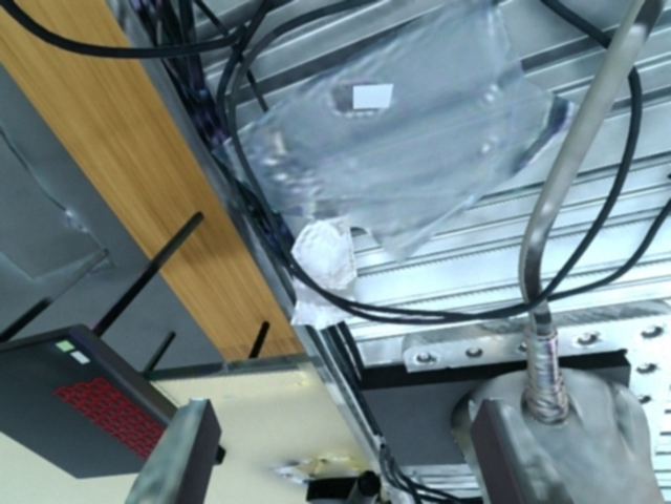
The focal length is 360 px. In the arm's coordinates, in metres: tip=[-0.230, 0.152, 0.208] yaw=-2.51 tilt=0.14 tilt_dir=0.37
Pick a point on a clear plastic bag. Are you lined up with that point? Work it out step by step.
Clear plastic bag: pixel (419, 92)
Where the gripper would land: (369, 193)
Gap right in the picture ~ 0.026 m
Gap up in the picture ~ 0.064 m
Picture right, in the arm's axes = (cos(yaw), sin(yaw)) = (cos(-2.51), sin(-2.51)) = (-0.807, -0.590)
Picture up, in the arm's axes = (-sin(yaw), cos(yaw)) = (0.590, -0.807)
Move = gap right * picture right + gap up * picture up = 0.026 * (-0.807, -0.590) + 0.064 * (0.590, -0.807) = (0.017, -0.067) m
New position = tip + move = (-0.230, 0.152) + (0.017, -0.067) = (-0.213, 0.085) m
Length of the move = sqrt(0.017**2 + (-0.067)**2) = 0.069 m
Lined up (within 0.02 m)? 0.069 >= 0.02, so no
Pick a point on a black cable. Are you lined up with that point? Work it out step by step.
Black cable: pixel (609, 202)
Where the gripper would land: (369, 193)
Gap right in the picture ~ 0.134 m
Gap up in the picture ~ 0.017 m, after correcting for the viewing angle (in raw pixels, the point is below the landing spot)
Picture right, in the arm's axes = (cos(yaw), sin(yaw)) = (cos(-2.51), sin(-2.51)) = (-0.807, -0.590)
Picture up, in the arm's axes = (-sin(yaw), cos(yaw)) = (0.590, -0.807)
Move = gap right * picture right + gap up * picture up = 0.134 * (-0.807, -0.590) + 0.017 * (0.590, -0.807) = (-0.098, -0.093) m
New position = tip + move = (-0.230, 0.152) + (-0.098, -0.093) = (-0.328, 0.059) m
Length of the move = sqrt((-0.098)**2 + (-0.093)**2) = 0.135 m
Lined up (within 0.02 m)? 0.135 >= 0.02, so no
